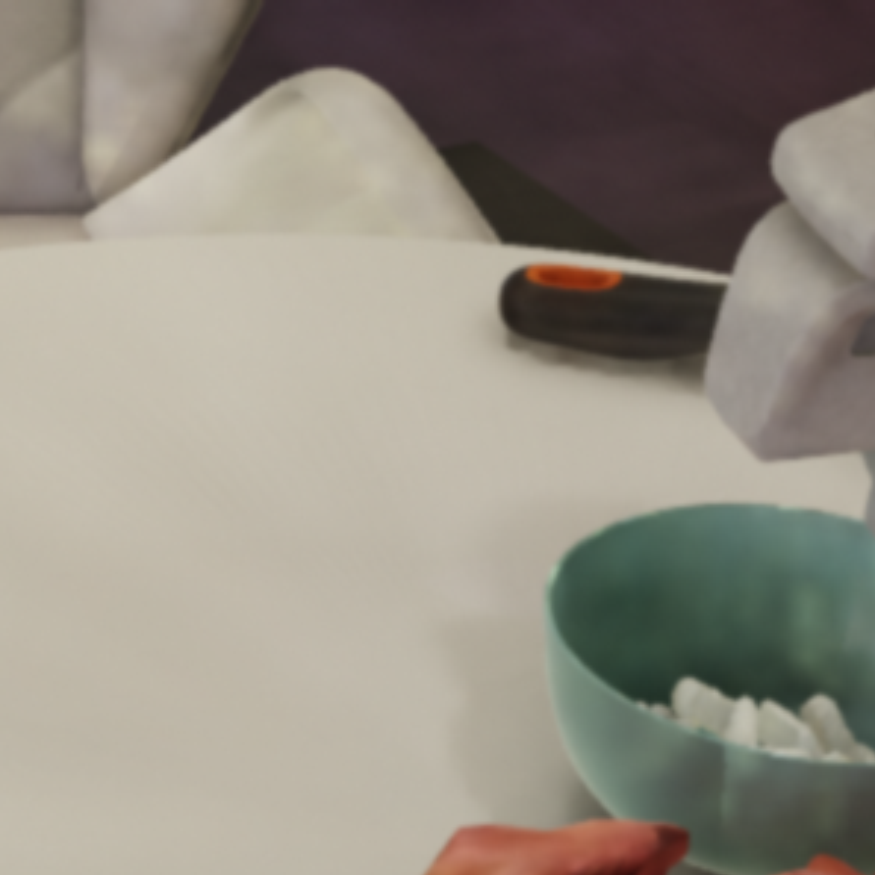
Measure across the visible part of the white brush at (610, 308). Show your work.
True size ≈ 3.3 cm
Edge pixels: (605, 356), (615, 271)
Size in the image = √((615 - 605)² + (356 - 271)²) = 86 px
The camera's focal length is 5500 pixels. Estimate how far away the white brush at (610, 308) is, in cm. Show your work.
Depth = focal length · true size / size in the image = 5500 · 3.3 / 86 = 211.0 cm
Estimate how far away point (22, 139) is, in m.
2.825
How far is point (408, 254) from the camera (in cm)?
216.5
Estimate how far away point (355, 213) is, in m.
2.586
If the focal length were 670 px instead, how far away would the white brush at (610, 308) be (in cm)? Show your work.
Depth = focal length · true size / size in the image = 670 · 3.3 / 86 = 25.7 cm
